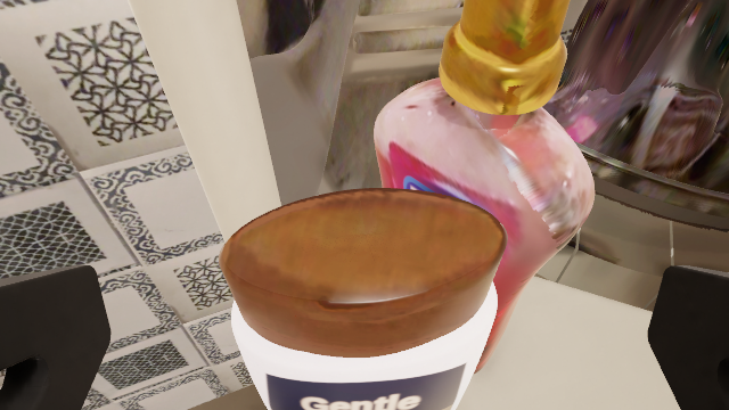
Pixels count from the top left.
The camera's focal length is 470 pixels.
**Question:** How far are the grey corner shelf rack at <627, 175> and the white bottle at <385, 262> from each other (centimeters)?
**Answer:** roughly 37.5 cm

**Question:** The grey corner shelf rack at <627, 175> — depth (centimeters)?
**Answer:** The camera is 40.9 cm from the grey corner shelf rack at <627, 175>.

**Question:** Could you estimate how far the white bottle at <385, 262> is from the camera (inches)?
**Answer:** Maybe 4.4 in.

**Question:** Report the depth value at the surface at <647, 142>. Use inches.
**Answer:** Looks like 16.7 in.

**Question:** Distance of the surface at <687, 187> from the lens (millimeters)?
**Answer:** 397 mm, roughly.

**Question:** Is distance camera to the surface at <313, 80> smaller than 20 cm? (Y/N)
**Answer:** N

